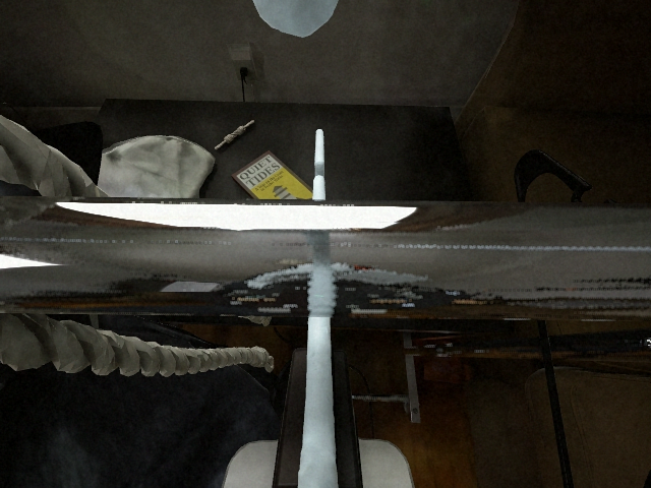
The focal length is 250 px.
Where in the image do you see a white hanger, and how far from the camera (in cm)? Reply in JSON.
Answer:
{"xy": [314, 465], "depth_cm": 4.3}

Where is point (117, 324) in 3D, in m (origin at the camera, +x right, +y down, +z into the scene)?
(-0.246, 0.096, 0.292)

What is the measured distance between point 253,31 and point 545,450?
1.313m

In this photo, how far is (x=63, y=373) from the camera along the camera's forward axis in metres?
0.191

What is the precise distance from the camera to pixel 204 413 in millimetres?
273

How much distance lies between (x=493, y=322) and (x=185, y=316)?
54.5 centimetres

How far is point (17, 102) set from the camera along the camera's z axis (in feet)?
3.491

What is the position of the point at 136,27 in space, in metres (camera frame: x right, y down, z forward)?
(-0.630, -0.721, 0.824)

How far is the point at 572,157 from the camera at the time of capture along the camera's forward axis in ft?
1.917

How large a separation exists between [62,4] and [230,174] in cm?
86.3

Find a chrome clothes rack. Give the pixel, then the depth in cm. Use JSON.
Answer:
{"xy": [583, 250], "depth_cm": 3.4}

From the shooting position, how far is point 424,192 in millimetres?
544

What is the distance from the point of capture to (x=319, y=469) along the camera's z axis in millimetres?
42

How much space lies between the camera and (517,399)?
55.1cm

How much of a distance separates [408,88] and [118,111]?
1006 millimetres

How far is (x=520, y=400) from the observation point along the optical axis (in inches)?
21.32

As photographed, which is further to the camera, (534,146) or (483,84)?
(483,84)

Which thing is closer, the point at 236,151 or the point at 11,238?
the point at 11,238

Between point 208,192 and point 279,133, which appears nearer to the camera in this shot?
point 208,192
